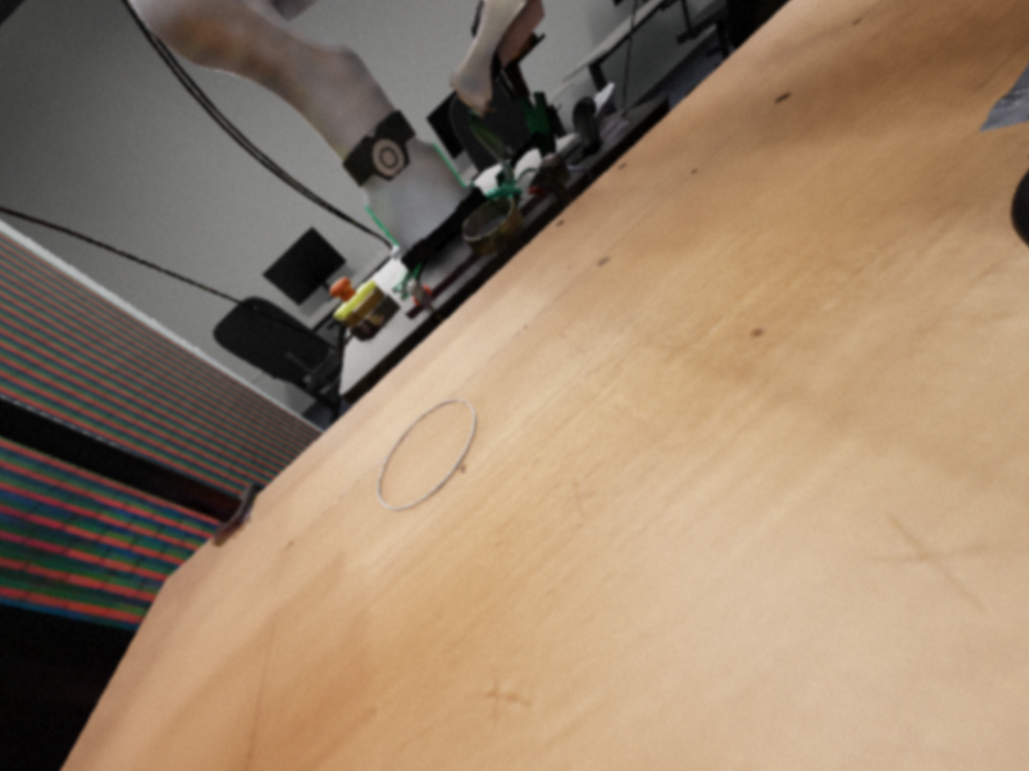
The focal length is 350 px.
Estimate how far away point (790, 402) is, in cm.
10.9
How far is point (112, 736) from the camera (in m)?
0.232
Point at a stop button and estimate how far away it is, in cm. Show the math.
Location: (377, 311)
Edges: (341, 323), (378, 286)
Size in the image = √((378 - 341)² + (323 - 286)²) = 52 px
Actual size ≈ 8.9 cm
Distance from the camera = focal length × actual size / size in the image = 350 × 8.9 / 52 = 59.9 cm
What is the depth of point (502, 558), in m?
0.136
